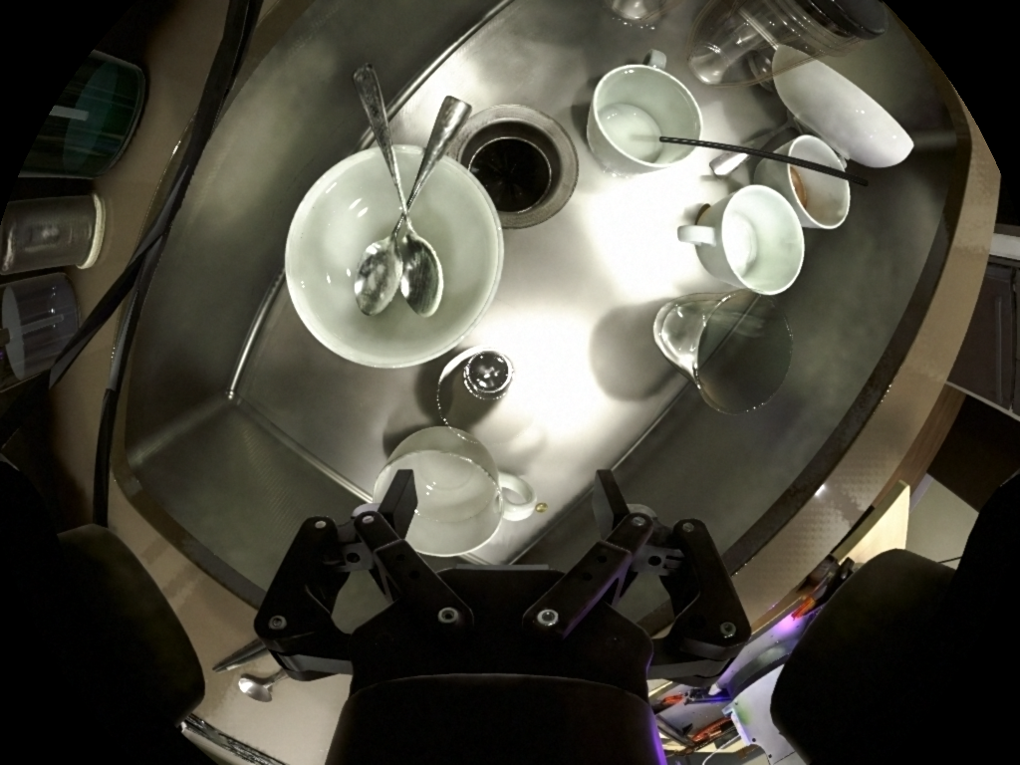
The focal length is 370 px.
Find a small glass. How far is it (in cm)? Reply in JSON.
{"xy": [497, 389], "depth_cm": 32.5}
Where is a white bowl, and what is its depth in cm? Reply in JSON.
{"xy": [383, 281], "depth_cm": 25.6}
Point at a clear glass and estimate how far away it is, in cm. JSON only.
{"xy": [735, 343], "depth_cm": 27.3}
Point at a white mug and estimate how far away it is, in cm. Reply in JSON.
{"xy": [619, 97], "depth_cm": 20.5}
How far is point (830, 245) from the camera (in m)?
0.25
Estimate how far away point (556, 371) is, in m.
0.34
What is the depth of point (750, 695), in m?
0.32
